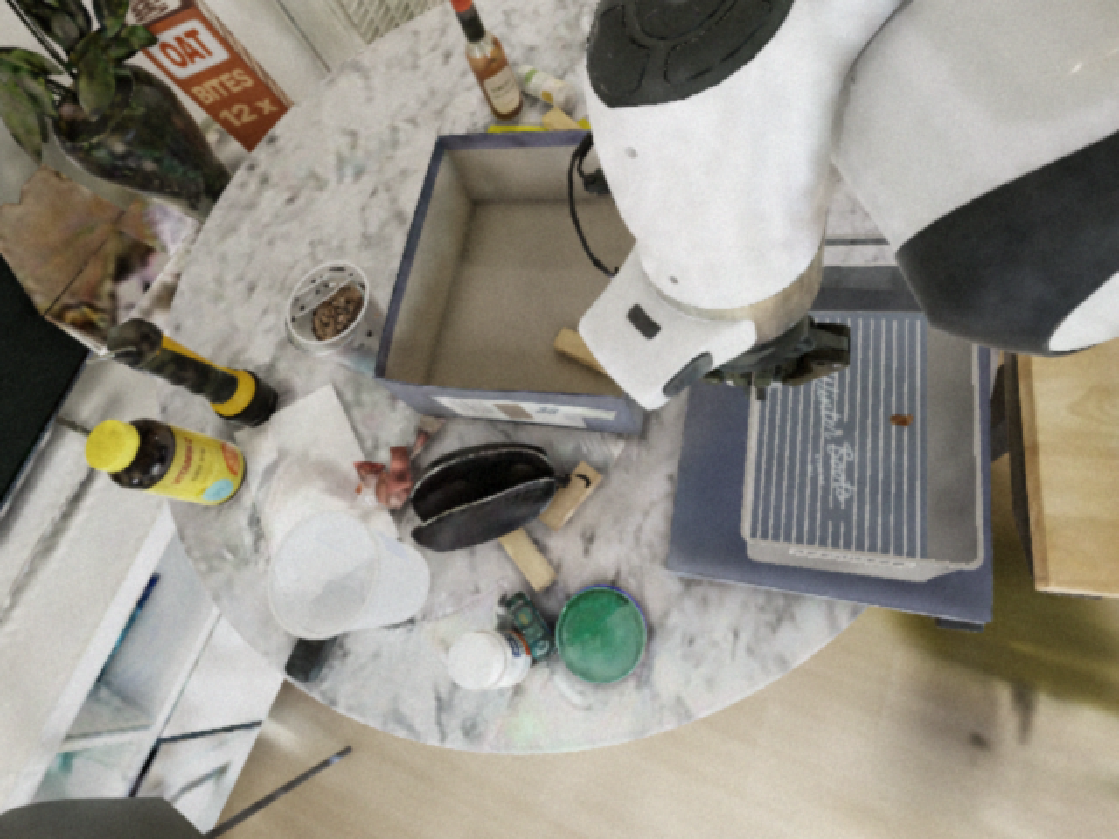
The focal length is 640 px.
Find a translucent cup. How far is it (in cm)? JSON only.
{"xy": [320, 575], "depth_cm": 66.1}
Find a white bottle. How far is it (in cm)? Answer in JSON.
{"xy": [478, 656], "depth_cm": 57.1}
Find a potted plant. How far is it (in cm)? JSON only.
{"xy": [156, 137], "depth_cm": 94.6}
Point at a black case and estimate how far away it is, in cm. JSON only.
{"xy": [464, 495], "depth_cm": 69.0}
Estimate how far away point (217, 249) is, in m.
0.950
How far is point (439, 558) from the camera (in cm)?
70.8
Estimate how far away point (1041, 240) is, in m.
0.180
